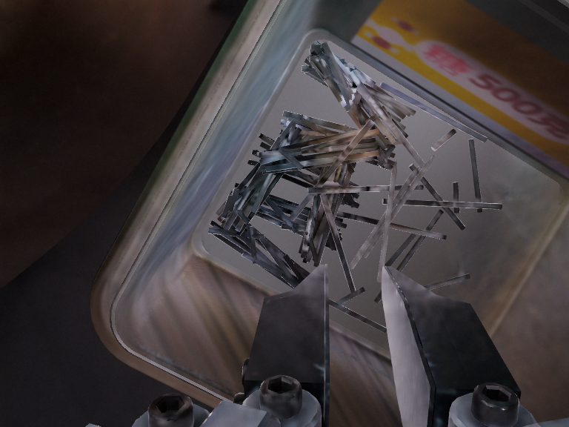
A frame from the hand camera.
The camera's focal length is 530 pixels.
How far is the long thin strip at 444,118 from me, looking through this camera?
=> 10.5 in
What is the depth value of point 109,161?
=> 7.2 in
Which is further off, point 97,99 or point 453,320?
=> point 97,99
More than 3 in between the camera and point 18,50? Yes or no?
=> yes
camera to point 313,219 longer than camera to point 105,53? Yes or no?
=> yes
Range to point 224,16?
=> 7.6 in
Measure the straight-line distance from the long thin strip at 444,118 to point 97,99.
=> 6.9 in
